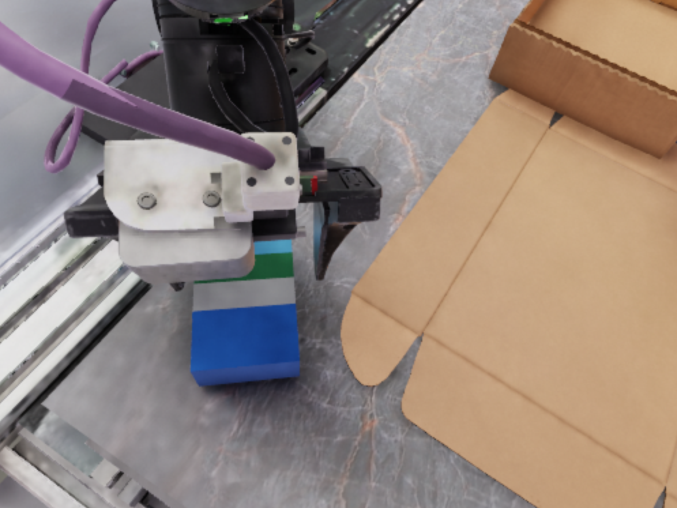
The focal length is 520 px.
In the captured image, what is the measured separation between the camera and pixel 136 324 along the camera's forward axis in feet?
1.18

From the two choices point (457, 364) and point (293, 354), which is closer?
point (293, 354)

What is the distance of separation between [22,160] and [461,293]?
1.166ft

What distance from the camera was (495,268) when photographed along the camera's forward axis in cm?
39.7

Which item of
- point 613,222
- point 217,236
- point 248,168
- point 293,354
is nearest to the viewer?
point 248,168

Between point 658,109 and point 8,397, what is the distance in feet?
1.76

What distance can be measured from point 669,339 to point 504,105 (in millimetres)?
251

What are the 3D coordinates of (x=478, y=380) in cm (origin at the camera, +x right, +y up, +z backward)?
(9.6, -8.6, -35.4)

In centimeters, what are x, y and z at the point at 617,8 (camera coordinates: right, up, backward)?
(32.9, 28.9, -58.2)

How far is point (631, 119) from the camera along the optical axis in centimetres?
45.3

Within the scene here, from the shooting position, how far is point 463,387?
35.1cm

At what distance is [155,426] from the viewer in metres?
0.33

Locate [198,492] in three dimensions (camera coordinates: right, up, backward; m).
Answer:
(-0.081, -0.138, -0.313)

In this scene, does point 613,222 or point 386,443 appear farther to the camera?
point 613,222

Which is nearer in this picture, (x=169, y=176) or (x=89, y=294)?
(x=169, y=176)

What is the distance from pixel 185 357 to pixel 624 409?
29.8 cm

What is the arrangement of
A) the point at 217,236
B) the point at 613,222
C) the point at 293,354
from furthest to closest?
the point at 613,222 → the point at 293,354 → the point at 217,236

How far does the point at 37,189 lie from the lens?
0.41 metres

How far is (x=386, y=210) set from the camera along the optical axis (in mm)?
421

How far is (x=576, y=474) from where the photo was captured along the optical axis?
1.075 ft

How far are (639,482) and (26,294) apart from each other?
0.42m

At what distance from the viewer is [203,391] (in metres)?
0.34

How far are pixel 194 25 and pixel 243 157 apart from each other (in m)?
0.11
